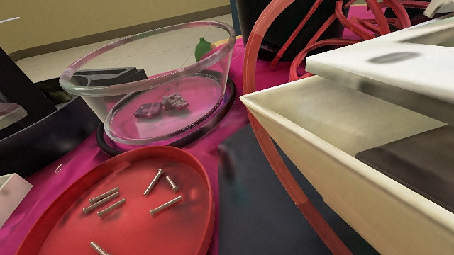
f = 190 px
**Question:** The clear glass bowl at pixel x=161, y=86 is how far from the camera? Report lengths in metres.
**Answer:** 0.124 metres.

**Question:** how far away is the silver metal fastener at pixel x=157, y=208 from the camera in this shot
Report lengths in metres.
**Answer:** 0.111 metres.

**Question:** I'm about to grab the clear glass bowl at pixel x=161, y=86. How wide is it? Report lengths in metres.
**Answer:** 0.117 metres.

